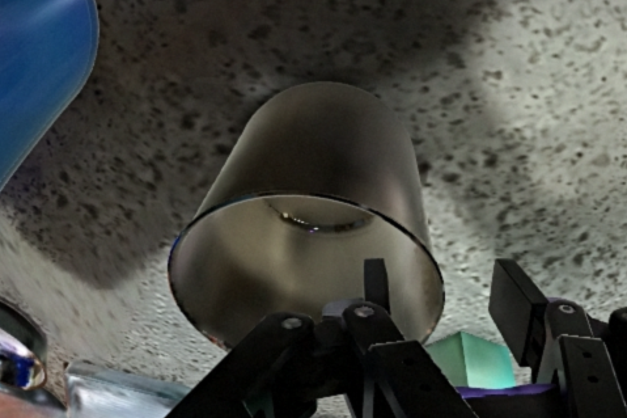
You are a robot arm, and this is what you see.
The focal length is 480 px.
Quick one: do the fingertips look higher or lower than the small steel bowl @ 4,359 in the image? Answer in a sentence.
The fingertips are higher in the image.
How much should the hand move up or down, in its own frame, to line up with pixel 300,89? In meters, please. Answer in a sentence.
The TCP, moving up or down in the tool frame to center on pixel 300,89, needs to go 0.065 m up.
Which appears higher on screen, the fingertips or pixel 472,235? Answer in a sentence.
In the picture, pixel 472,235 appears higher than the fingertips.
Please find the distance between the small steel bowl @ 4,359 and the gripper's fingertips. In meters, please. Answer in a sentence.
From the fingertips, the distance to the small steel bowl @ 4,359 comes to 0.393 m.
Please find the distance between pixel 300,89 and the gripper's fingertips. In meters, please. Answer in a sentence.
From the fingertips, the distance to pixel 300,89 comes to 0.090 m.
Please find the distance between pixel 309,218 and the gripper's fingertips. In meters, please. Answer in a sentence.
From the fingertips, the distance to pixel 309,218 comes to 0.090 m.
